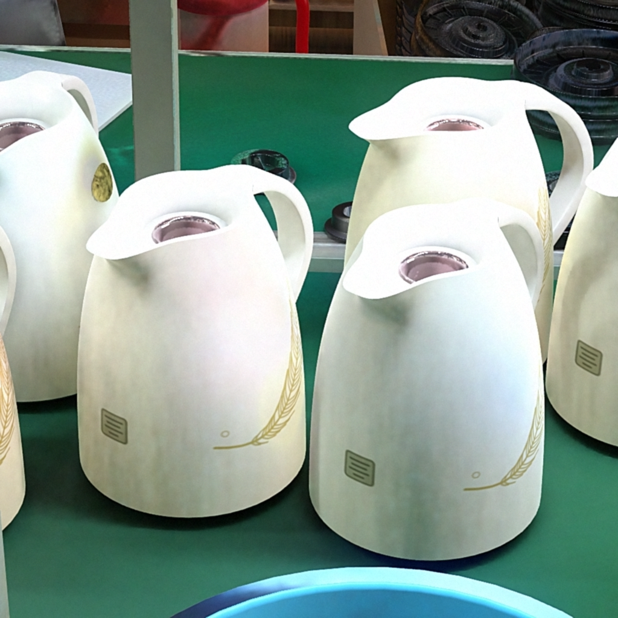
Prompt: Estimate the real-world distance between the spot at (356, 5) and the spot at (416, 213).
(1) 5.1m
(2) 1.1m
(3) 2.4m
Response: 2

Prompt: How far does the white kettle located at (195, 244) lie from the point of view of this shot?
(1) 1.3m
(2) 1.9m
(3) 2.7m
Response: 1

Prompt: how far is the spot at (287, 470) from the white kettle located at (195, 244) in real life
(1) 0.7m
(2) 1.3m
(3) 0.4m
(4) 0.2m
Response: 4

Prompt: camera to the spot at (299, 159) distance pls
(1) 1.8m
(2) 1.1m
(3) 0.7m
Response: 1

